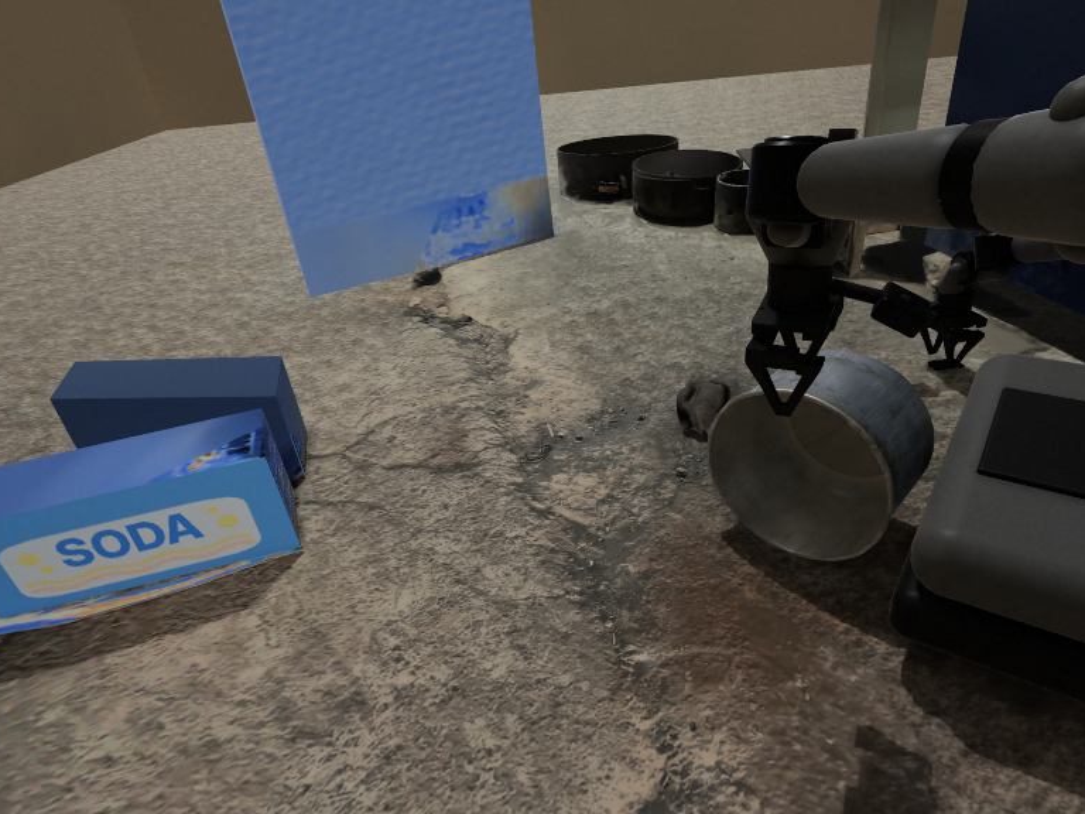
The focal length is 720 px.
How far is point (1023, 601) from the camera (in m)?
0.710
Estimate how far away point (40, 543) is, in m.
1.060
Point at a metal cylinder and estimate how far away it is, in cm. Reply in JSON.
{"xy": [784, 476], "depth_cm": 111.5}
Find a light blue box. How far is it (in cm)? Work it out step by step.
Location: (212, 481)
Opposite edges: (98, 445), (132, 587)
Size in the image = sqrt((132 - 98)^2 + (587 - 445)^2) = 146 px
Real size: about 23.2 cm
Depth = focal length * real size / size in the image = 720 * 23.2 / 146 = 114.4 cm
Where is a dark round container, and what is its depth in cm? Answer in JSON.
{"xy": [690, 197], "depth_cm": 208.4}
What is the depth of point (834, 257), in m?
0.639
